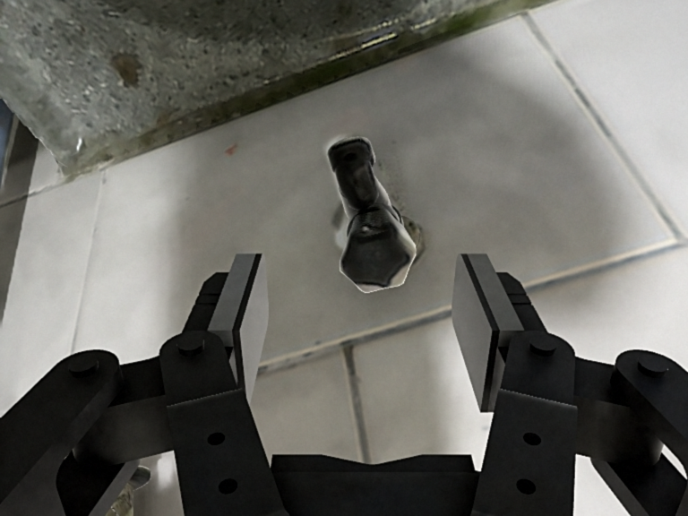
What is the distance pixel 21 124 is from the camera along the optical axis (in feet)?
1.740

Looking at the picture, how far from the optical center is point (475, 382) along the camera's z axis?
133 millimetres

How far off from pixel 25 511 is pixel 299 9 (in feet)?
1.382

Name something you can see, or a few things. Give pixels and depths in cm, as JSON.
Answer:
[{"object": "black wall tap", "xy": [363, 186], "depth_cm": 25.6}]

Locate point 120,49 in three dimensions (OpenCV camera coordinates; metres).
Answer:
(-0.156, -0.145, 0.408)

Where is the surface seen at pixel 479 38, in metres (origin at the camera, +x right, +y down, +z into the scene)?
(0.092, -0.148, 0.396)

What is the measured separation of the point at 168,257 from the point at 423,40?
0.229 m

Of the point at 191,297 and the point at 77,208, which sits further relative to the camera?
the point at 77,208

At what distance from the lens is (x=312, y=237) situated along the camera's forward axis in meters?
0.333

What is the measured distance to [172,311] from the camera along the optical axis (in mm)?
333

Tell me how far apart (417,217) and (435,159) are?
43mm

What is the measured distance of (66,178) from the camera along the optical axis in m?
0.451

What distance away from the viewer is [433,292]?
0.286 meters

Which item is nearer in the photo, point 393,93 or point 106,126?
point 393,93

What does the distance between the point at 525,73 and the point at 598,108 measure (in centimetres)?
5.6

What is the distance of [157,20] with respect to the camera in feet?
1.347

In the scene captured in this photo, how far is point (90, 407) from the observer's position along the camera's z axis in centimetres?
9.9

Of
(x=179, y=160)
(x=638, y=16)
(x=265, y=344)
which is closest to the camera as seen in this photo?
(x=265, y=344)
